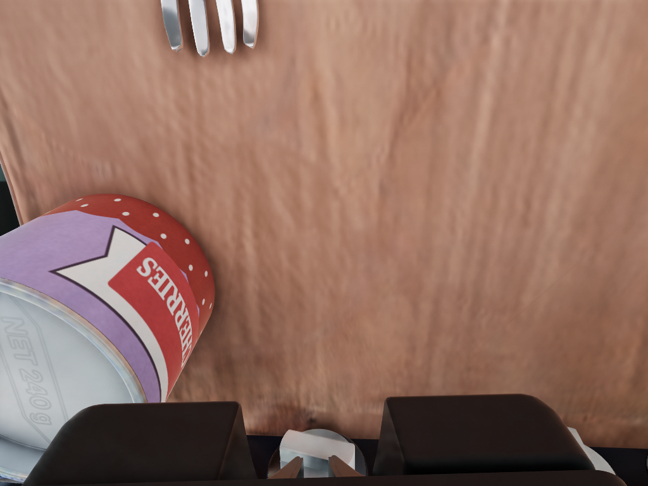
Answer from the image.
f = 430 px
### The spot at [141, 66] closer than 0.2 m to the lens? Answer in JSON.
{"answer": true}

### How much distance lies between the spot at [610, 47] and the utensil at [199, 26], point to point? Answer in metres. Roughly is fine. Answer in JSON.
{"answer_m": 0.11}

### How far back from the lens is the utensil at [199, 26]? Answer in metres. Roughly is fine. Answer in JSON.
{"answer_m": 0.11}

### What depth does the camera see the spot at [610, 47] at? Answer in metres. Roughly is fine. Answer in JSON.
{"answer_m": 0.11}

